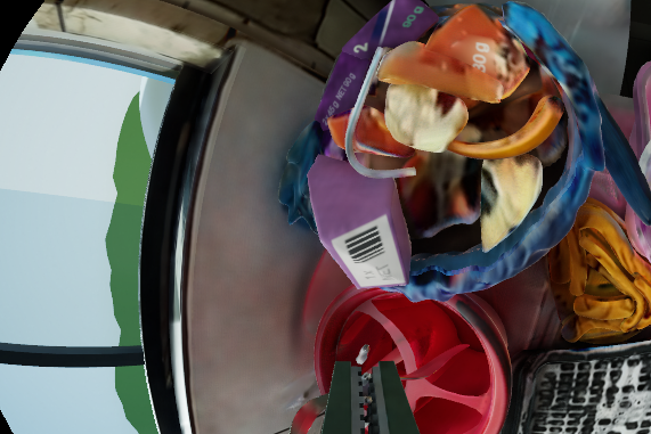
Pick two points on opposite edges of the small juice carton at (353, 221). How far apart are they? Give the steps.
Real span: about 4.1 cm
Opposite edges: (318, 230), (402, 210)
Apparent span = sqrt((402 - 318)^2 + (230 - 210)^2) = 86 px
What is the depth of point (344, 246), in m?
0.118
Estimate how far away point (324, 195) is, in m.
0.136
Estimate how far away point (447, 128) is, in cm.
10.6
